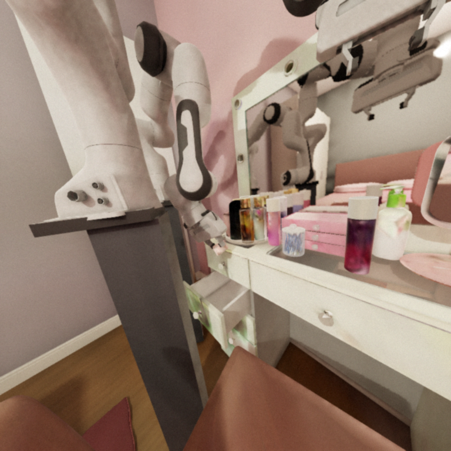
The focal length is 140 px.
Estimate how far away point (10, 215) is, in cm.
77.8
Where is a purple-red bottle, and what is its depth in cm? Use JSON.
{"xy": [358, 258], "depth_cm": 32.8}
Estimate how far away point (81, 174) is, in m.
0.284
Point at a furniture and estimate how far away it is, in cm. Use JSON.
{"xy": [426, 347], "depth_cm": 23.8}
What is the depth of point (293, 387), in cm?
40.3
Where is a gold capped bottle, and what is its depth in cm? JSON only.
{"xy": [261, 234], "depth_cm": 56.9}
